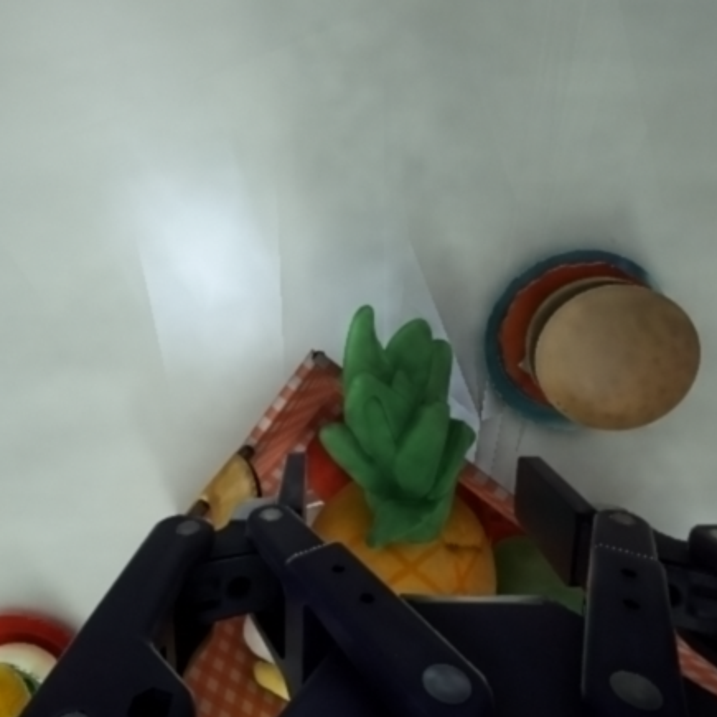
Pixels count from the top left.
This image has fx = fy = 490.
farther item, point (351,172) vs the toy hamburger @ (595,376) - point (351,172)
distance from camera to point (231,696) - 244 mm
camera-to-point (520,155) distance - 265 mm
